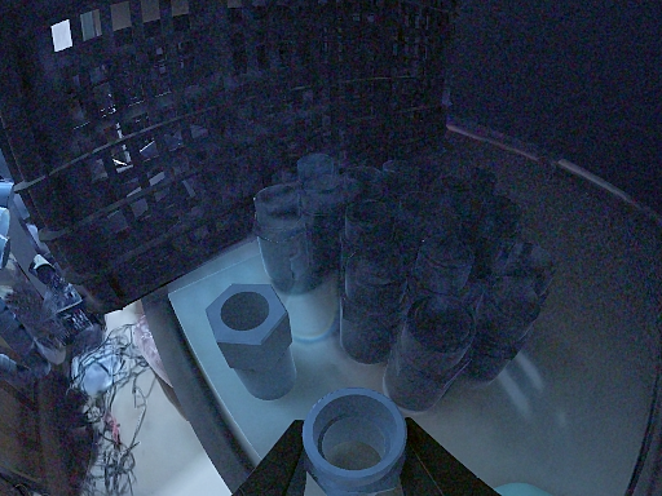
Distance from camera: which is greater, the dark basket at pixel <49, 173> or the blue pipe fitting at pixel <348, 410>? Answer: The dark basket is farther.
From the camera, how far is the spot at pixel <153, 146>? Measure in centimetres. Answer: 32.7 centimetres, roughly.
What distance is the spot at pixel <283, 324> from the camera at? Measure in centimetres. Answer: About 10.4 centimetres from the camera.
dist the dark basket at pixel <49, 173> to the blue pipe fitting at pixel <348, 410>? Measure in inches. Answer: 7.2 inches
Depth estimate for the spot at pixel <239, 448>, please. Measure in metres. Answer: It's 0.113 metres away.
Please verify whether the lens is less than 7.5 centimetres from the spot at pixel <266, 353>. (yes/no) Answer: No.
